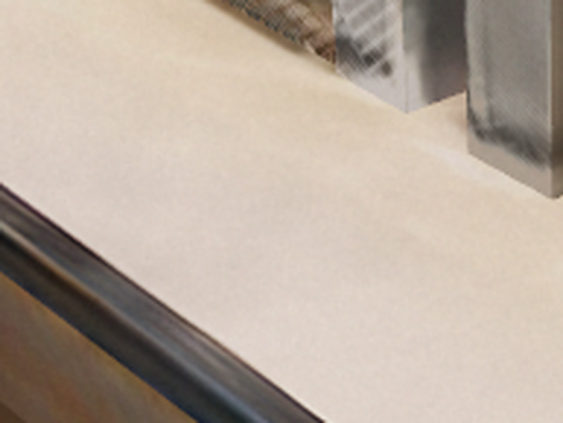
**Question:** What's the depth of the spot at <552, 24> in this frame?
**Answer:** Approximately 111.6 cm.

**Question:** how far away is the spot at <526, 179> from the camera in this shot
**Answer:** Approximately 115.9 cm.

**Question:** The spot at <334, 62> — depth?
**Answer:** Approximately 125.6 cm.

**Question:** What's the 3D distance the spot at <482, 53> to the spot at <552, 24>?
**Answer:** Approximately 4.7 cm.

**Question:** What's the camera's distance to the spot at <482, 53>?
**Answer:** Approximately 115.7 cm.

